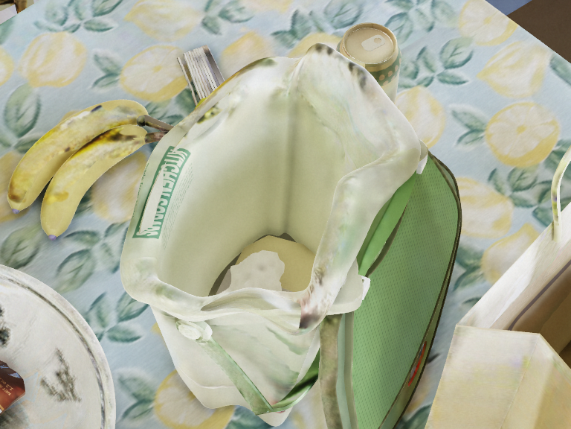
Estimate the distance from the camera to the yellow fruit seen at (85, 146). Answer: 135 cm
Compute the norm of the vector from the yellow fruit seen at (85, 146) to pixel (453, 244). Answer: 38 cm
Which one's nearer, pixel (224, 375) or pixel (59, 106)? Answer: pixel (224, 375)
